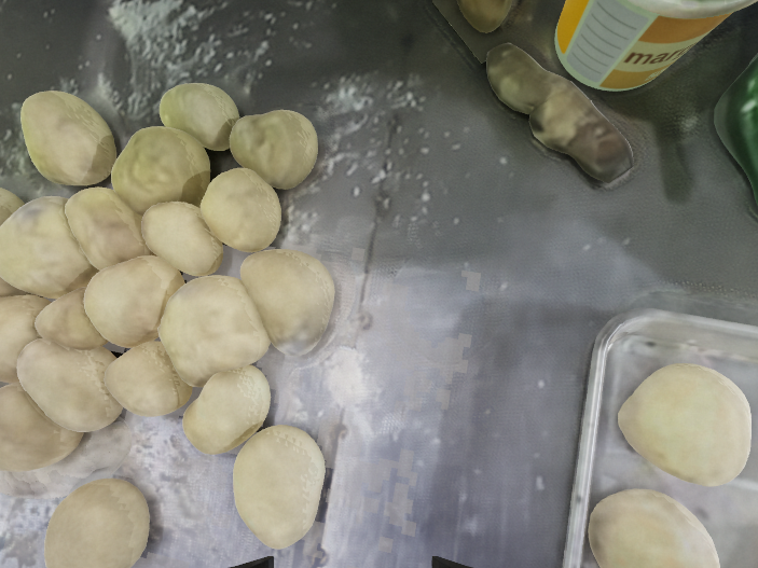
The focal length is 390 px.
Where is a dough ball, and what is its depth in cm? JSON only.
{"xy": [124, 299], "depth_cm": 26.3}
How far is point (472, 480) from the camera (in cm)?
27.8
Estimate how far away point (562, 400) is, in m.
0.28
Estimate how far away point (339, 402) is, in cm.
29.3
